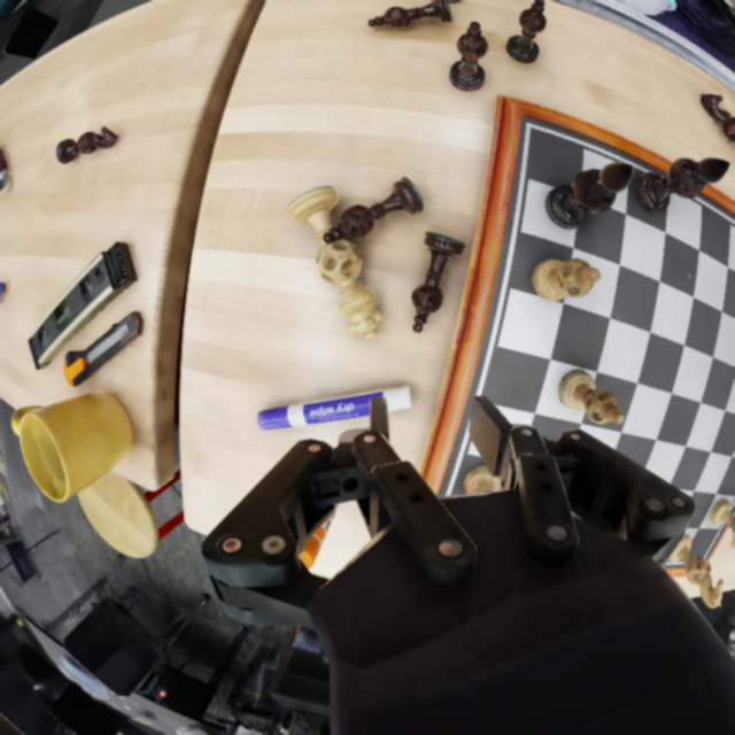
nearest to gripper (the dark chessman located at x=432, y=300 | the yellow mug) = The dark chessman.
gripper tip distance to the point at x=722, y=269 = 28.4 centimetres.
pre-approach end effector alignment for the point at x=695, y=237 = Right 23.0 centimetres and up 11.2 centimetres.
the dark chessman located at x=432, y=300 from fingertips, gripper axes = Right 1.4 centimetres, up 4.2 centimetres and forward 7.9 centimetres.
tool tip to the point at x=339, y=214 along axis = 11.8 centimetres.
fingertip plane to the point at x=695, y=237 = 5.3 centimetres.
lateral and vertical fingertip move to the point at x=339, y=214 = Left 4.8 centimetres and up 10.2 centimetres.
